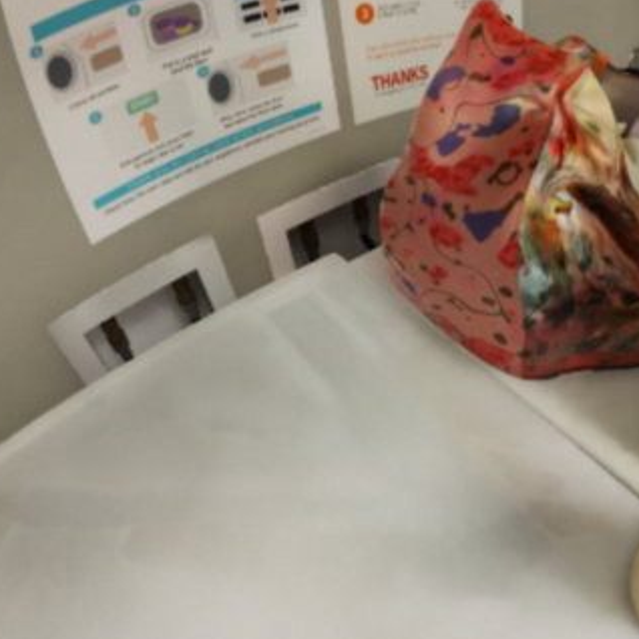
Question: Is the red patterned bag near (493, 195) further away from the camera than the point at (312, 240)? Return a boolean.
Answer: false

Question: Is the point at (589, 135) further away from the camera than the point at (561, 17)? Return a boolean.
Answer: false

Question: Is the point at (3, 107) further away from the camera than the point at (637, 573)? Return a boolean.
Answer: true

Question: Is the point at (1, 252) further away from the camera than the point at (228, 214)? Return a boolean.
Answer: false

